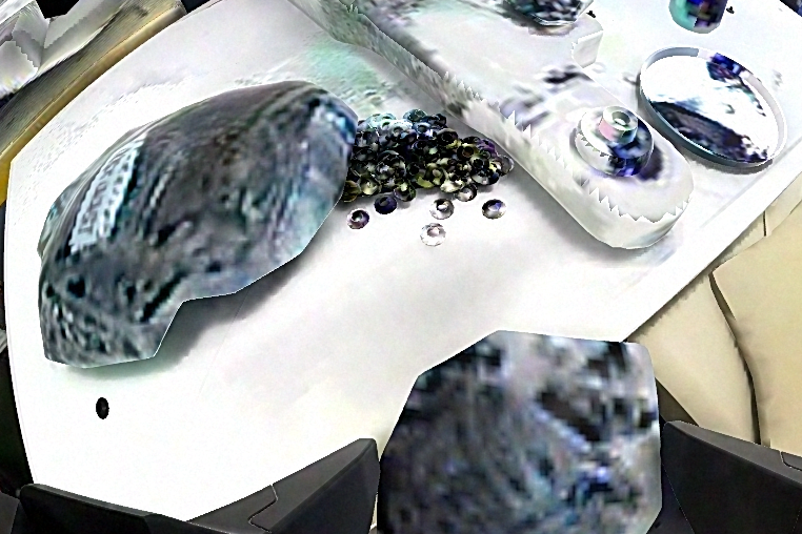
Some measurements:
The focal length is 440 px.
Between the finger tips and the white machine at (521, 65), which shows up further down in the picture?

the finger tips

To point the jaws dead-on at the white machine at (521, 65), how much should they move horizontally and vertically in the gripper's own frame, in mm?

right: 9 mm, up: 126 mm

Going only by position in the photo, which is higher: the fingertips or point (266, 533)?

the fingertips

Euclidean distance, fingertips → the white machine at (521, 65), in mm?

154 mm

